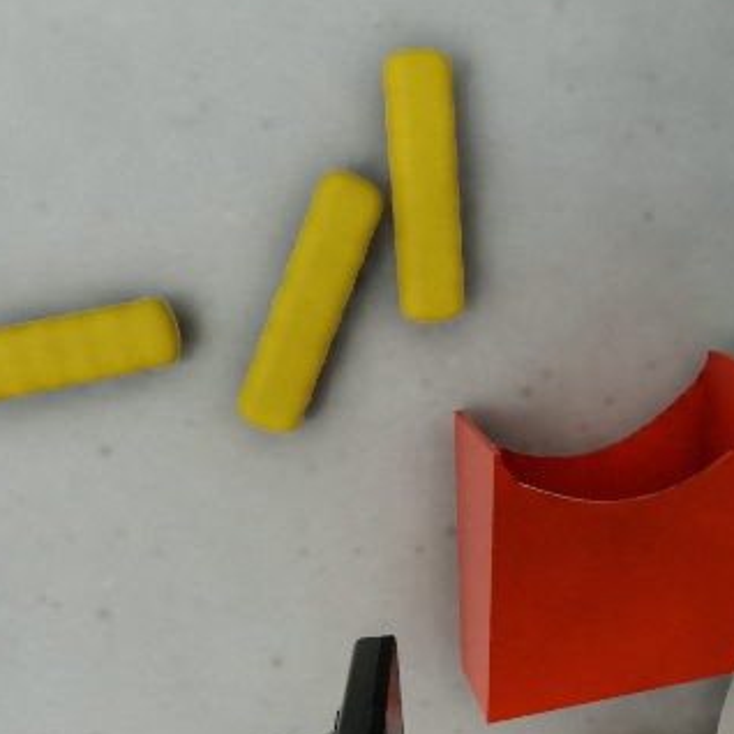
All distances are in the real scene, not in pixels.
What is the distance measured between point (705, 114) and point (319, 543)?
12.7 centimetres

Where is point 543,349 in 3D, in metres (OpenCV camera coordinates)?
(0.040, -0.004, 0.224)

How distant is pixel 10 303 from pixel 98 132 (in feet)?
0.123

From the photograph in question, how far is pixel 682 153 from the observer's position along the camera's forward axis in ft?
0.727

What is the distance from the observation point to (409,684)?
0.757 ft

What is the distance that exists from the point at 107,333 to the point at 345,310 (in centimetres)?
4.9

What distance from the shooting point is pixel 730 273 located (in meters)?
0.227

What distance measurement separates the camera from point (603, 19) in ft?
0.706

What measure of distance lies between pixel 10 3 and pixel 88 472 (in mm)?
90

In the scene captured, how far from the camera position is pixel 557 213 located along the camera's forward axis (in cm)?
22.0

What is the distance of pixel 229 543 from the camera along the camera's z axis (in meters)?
0.220

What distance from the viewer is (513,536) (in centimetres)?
19.4

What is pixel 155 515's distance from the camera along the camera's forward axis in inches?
8.54

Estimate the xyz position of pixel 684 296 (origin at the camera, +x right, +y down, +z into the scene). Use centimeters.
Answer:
(7.3, -1.6, 22.6)
